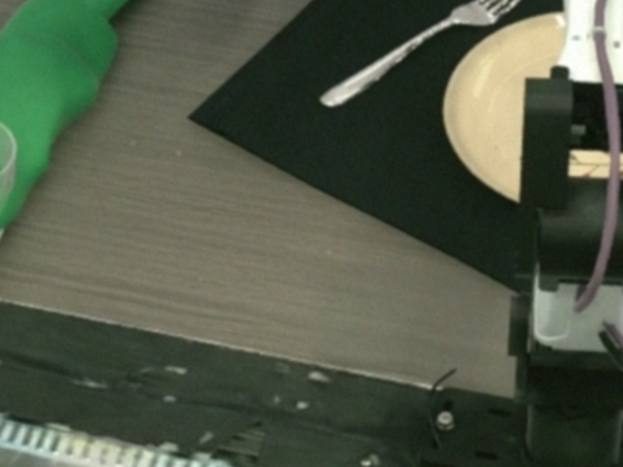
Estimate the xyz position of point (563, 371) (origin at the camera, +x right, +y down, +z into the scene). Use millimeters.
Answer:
(166, 91, 2951)

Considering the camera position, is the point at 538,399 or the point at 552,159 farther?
the point at 538,399

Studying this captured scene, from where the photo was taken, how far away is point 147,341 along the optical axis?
121.77 inches

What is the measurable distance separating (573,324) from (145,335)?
0.39m

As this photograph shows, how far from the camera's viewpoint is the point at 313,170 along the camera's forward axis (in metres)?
3.21

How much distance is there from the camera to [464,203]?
3.18 metres

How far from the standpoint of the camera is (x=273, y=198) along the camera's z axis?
3193mm

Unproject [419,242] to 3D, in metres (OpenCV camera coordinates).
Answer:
(0.077, 0.006, 3.163)

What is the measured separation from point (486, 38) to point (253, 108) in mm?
182

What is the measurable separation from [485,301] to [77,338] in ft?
0.94

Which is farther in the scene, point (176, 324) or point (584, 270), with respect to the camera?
point (176, 324)

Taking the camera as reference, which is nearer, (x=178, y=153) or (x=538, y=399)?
(x=538, y=399)

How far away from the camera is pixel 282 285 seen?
3.13 meters

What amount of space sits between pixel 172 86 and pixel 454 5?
224mm

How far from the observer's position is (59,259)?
3.15 metres

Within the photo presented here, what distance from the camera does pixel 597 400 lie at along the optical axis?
2.93 metres

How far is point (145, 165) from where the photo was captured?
321.5 centimetres

